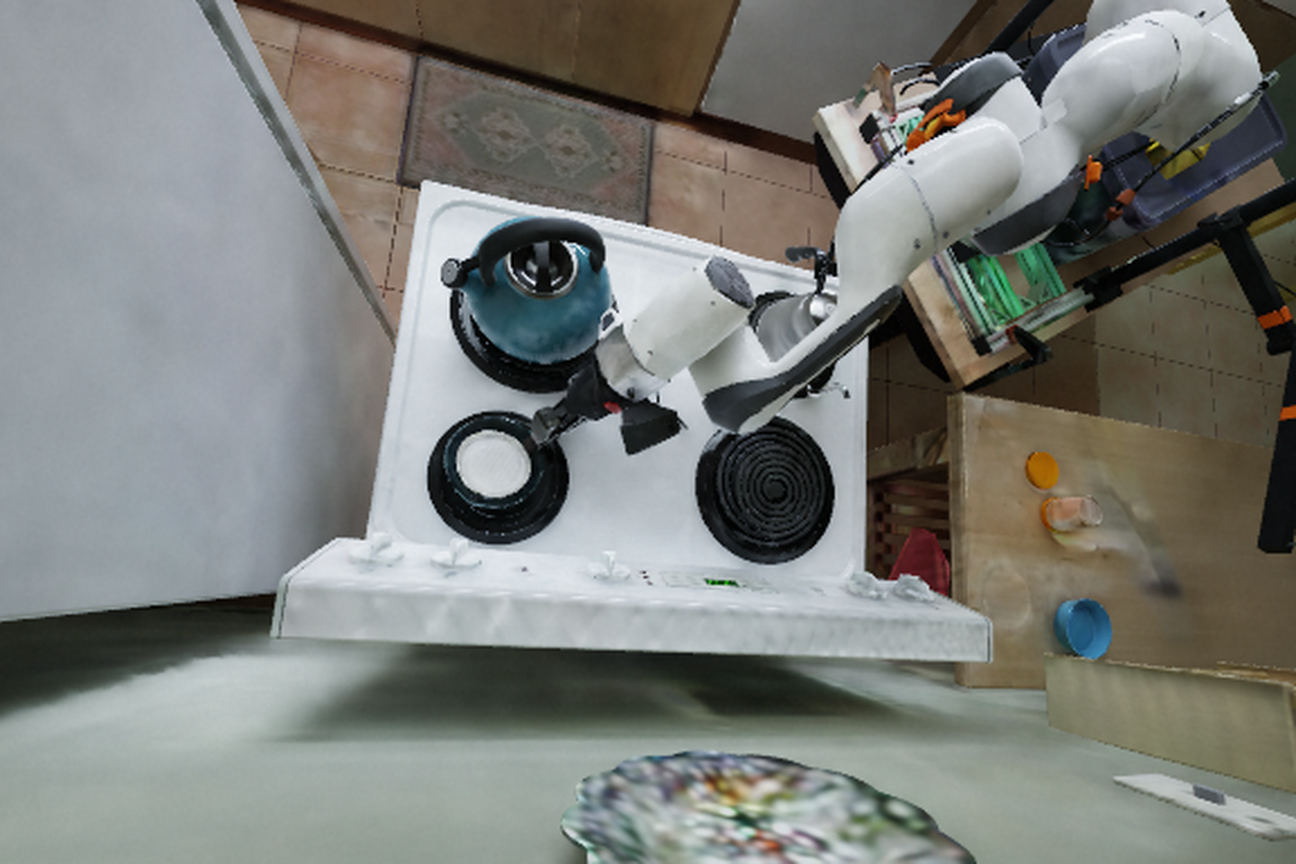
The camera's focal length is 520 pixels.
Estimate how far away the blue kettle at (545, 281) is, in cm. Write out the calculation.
True size: about 19.9 cm
Edges: (483, 332), (601, 236)
Apparent size = sqrt((601 - 483)^2 + (332 - 236)^2) = 152 px
Depth = focal length * true size / apparent size = 520 * 19.9 / 152 = 68.1 cm
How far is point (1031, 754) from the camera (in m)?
0.566
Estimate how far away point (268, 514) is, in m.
0.876
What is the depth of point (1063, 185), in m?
0.590
